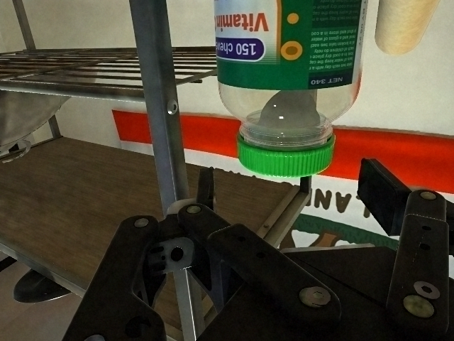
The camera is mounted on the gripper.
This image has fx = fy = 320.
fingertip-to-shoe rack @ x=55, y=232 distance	362 mm
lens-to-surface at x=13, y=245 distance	396 mm
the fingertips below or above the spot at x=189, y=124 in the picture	below
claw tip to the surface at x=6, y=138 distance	374 mm
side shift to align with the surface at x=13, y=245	284 mm left
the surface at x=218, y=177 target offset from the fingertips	35 mm left, 165 mm down, 328 mm forward
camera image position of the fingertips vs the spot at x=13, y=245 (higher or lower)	higher
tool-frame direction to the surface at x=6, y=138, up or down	down
